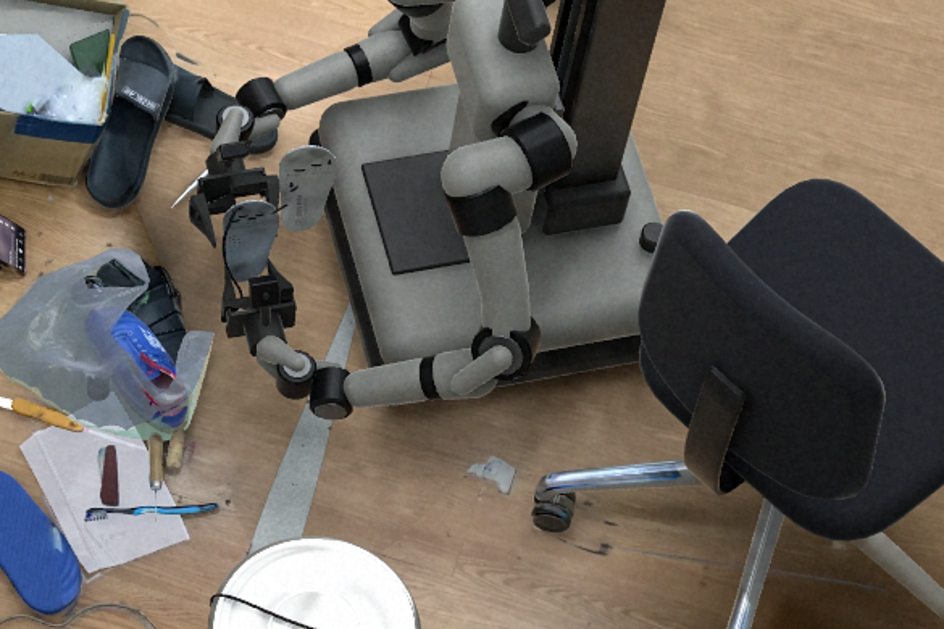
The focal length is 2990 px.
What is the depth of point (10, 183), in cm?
471.1
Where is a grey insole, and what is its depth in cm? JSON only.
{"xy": [302, 171], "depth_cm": 423.7}
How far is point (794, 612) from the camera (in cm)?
441.9
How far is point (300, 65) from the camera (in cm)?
485.9
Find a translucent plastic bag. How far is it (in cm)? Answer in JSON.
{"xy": [70, 342], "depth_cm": 452.3}
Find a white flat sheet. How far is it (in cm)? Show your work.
Location: (68, 473)
Endpoints: (55, 513), (149, 466)
Apparent size = sqrt((149 - 55)^2 + (513 - 466)^2) = 105 px
Actual size ≈ 16.1 cm
Distance = focal length * actual size / apparent size = 2990 * 16.1 / 105 = 458.5 cm
